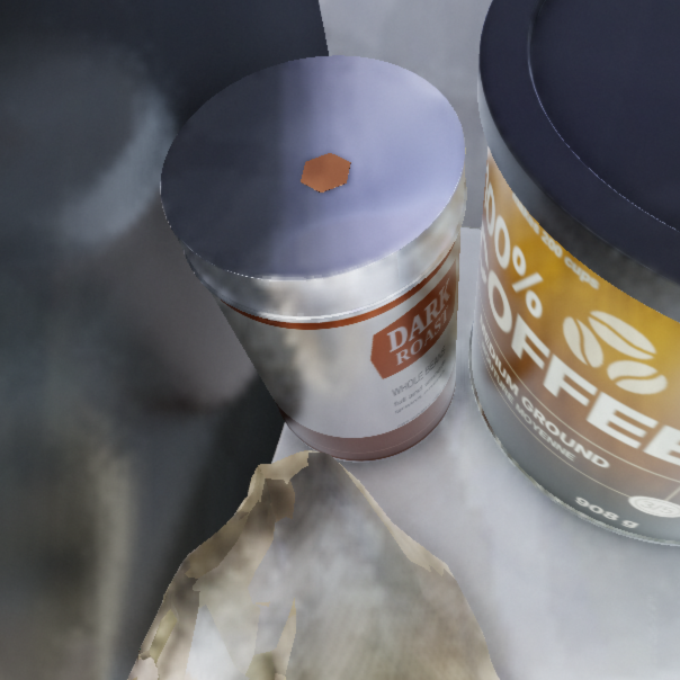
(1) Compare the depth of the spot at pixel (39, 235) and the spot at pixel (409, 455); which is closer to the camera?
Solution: the spot at pixel (39, 235)
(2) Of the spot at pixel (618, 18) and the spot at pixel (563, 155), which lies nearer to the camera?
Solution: the spot at pixel (563, 155)
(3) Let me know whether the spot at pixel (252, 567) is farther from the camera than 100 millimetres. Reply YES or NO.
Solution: YES
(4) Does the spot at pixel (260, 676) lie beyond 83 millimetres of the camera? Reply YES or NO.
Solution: YES
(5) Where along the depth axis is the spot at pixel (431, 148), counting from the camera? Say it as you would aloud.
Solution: one hundred sixty-eight millimetres
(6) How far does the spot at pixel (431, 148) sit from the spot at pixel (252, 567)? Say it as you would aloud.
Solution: one hundred forty millimetres
